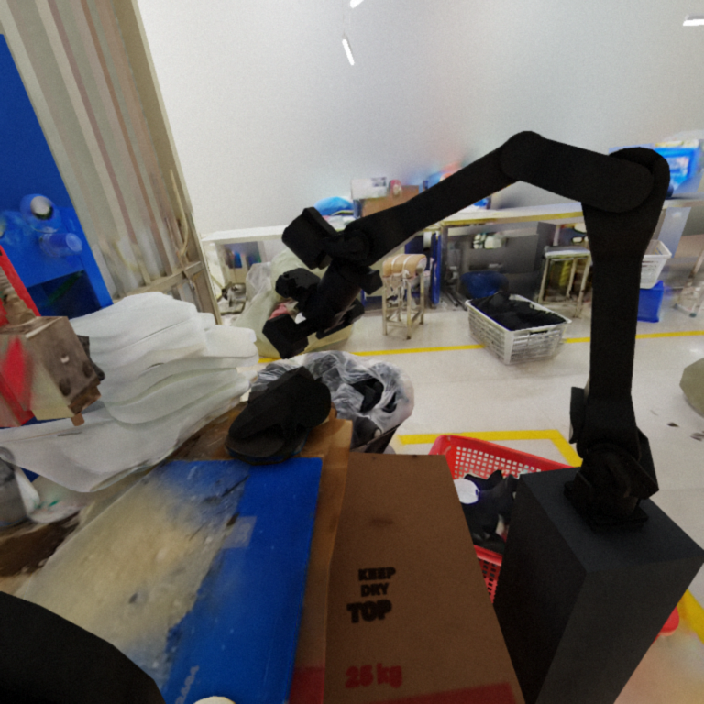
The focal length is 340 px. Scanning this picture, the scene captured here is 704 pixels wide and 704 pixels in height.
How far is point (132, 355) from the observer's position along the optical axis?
515 millimetres

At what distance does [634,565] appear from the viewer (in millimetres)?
377

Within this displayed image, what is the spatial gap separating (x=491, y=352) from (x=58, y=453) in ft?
7.082

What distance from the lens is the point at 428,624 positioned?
1.382ft

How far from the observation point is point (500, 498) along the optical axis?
1052 mm

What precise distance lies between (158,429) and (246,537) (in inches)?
9.56

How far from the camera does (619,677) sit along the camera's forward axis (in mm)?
512

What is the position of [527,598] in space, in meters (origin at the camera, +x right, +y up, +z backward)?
(0.262, -0.368, -0.514)

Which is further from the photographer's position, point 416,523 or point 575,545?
point 416,523

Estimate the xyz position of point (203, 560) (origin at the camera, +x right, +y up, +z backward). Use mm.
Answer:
(-179, -251, -414)

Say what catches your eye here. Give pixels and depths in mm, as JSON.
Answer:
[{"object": "white plastic crate", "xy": [499, 322], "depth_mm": 2133}, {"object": "single black shoe", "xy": [303, 401], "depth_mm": 619}, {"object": "stool", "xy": [395, 265], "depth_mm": 2328}]

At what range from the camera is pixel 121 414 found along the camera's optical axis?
51.2 centimetres

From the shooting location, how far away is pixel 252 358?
634mm

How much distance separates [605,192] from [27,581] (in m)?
0.723

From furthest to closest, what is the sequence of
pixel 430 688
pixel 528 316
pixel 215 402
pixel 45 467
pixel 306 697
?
pixel 528 316 > pixel 215 402 > pixel 45 467 > pixel 430 688 > pixel 306 697

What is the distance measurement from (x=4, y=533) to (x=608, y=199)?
0.799m

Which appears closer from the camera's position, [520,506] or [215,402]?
[520,506]

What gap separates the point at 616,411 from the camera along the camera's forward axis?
1.170 ft
